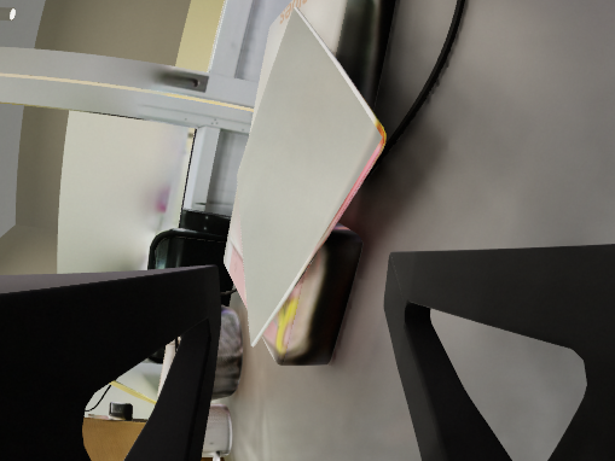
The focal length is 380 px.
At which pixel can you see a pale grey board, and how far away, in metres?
(288,146), 0.263 metres

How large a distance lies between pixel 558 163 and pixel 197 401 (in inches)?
5.37

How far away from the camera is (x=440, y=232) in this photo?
0.574 ft

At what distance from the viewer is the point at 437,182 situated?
180 mm

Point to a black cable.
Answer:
[453, 30]

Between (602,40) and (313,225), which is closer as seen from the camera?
(602,40)

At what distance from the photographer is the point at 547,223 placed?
0.394 ft

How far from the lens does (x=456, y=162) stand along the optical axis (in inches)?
6.65

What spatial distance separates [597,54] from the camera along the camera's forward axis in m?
0.098

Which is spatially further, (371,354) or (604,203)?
(371,354)

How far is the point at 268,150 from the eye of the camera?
30.7 cm

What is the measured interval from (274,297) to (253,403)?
8.56 inches

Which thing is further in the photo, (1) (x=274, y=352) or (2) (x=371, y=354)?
(1) (x=274, y=352)

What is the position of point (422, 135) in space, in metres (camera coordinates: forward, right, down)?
(0.194, 0.062, -0.051)

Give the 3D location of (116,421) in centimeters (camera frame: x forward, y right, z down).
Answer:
(48.5, -29.1, 30.1)

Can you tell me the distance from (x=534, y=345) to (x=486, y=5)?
15.4 cm

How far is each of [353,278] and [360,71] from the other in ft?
0.432

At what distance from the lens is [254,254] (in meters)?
0.308

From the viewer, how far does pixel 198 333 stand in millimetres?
71
